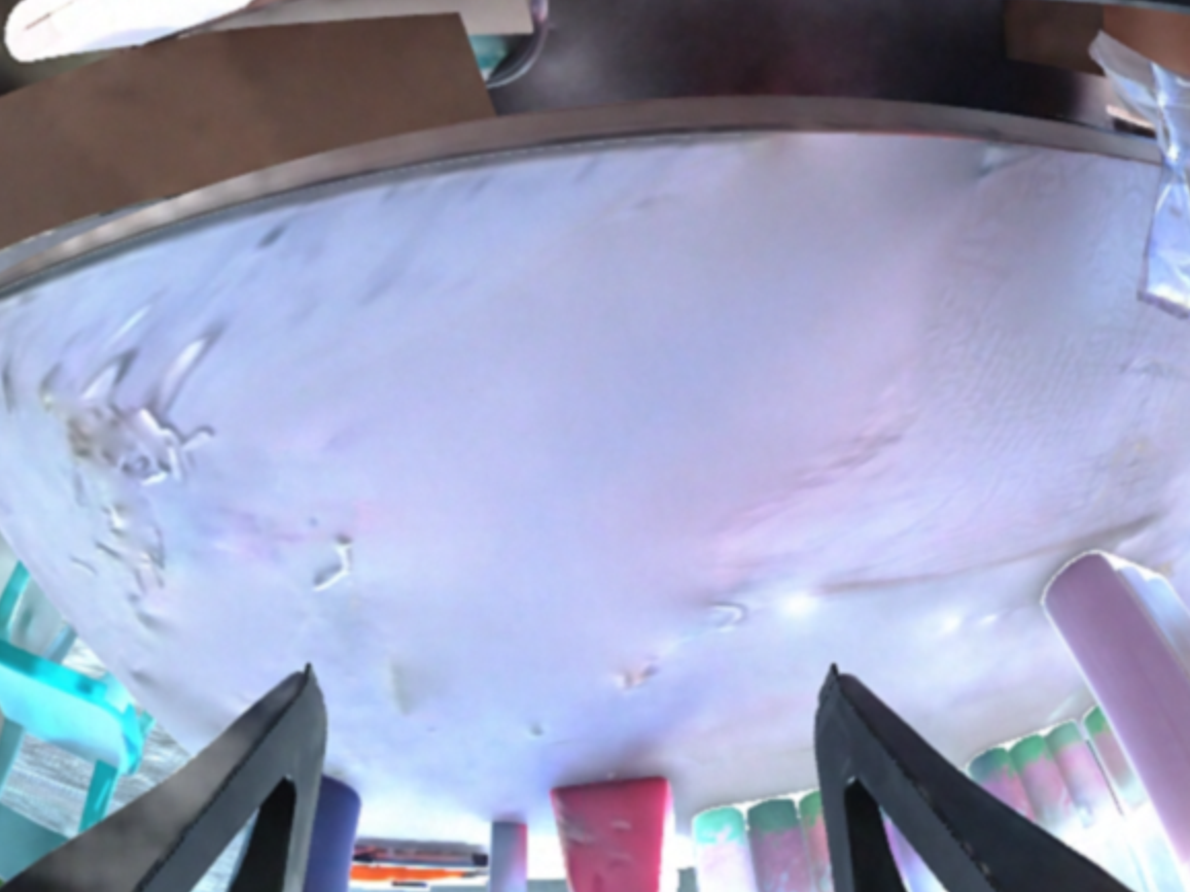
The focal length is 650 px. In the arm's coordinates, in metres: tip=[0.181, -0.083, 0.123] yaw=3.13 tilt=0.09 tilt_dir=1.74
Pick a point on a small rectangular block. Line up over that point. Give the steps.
Small rectangular block: at (505, 853)
Going straight down, the gripper lands at: (559, 369)
Error right in the image: about -0.038 m
Error up in the image: about -0.357 m
Image right, in the arm's axes = (cos(yaw), sin(yaw)) = (cos(3.13), sin(3.13)) = (-1.000, 0.012)
Image up, in the arm's axes = (-sin(yaw), cos(yaw)) = (-0.012, -1.000)
Move = error right * image right + error up * image up = -0.038 * (-1.000, 0.012) + (-0.357) * (-0.012, -1.000) = (0.042, 0.357) m
Target = tip + move = (0.181, -0.083) + (0.042, 0.357) = (0.223, 0.274) m
Distance to move = sqrt(0.042^2 + 0.357^2) = 0.359 m
Lined up to begin with (within 0.02 m)? 0.359 >= 0.02, so no
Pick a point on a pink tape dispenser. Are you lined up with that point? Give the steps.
Pink tape dispenser: at (602, 864)
Going straight down, the gripper lands at: (559, 369)
Error right in the image: about 0.025 m
Error up in the image: about -0.296 m
Image right, in the arm's axes = (cos(yaw), sin(yaw)) = (cos(3.13), sin(3.13)) = (-1.000, 0.012)
Image up, in the arm's axes = (-sin(yaw), cos(yaw)) = (-0.012, -1.000)
Move = error right * image right + error up * image up = 0.025 * (-1.000, 0.012) + (-0.296) * (-0.012, -1.000) = (-0.021, 0.296) m
Target = tip + move = (0.181, -0.083) + (-0.021, 0.296) = (0.160, 0.213) m
Distance to move = sqrt((-0.021)^2 + 0.296^2) = 0.297 m
Lined up (within 0.02 m)? 0.297 >= 0.02, so no
